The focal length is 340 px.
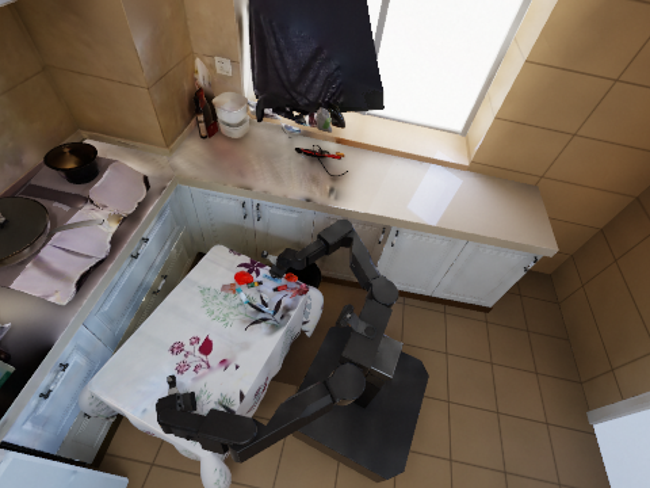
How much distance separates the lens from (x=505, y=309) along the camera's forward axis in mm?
2422

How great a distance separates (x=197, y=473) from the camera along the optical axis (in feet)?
5.45

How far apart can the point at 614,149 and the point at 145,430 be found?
2682 mm

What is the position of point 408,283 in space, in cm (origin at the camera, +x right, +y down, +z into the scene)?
(57.3, 27.5, 227.9)

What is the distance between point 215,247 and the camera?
5.838ft

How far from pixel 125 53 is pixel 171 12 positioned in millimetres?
345

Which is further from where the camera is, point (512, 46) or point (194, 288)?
point (512, 46)

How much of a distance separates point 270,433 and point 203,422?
202mm

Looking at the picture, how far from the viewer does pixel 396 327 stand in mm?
2250

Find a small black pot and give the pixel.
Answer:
(72,175)

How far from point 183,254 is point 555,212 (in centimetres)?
246.8

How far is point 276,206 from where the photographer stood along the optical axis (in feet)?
6.26

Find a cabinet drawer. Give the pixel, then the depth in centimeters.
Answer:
(137, 270), 167.3 centimeters

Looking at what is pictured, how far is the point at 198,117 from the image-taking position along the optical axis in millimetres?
1910

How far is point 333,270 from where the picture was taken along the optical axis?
229.9 cm

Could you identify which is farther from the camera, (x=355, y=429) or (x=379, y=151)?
(x=379, y=151)

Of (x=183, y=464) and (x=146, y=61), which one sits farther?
(x=183, y=464)

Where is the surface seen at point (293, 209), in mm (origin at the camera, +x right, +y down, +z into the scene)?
(-177, -194, 1904)

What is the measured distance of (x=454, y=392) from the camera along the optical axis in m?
2.02
